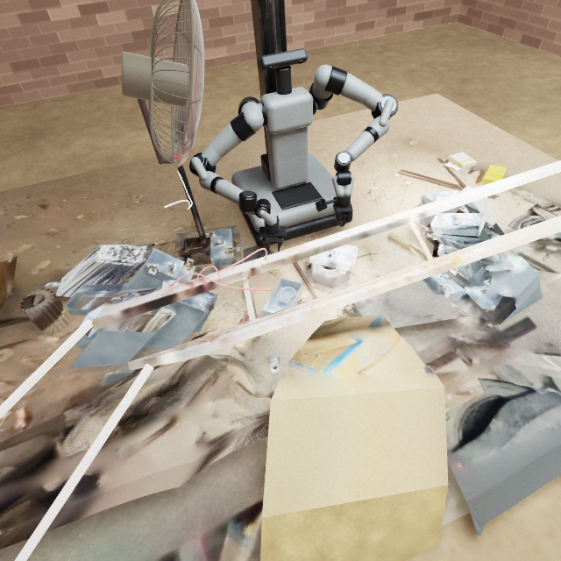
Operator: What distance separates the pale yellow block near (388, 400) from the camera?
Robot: Roughly 96.7 centimetres from the viewpoint.
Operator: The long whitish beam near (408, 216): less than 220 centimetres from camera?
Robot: Yes
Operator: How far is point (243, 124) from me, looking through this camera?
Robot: It's roughly 136.5 centimetres from the lens.
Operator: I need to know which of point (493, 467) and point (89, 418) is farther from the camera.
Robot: The more distant is point (89, 418).
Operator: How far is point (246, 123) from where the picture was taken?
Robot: Its depth is about 136.1 centimetres.
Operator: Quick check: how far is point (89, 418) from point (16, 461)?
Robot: It comes to 21.2 centimetres.
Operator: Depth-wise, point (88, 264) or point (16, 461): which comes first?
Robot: It's point (16, 461).
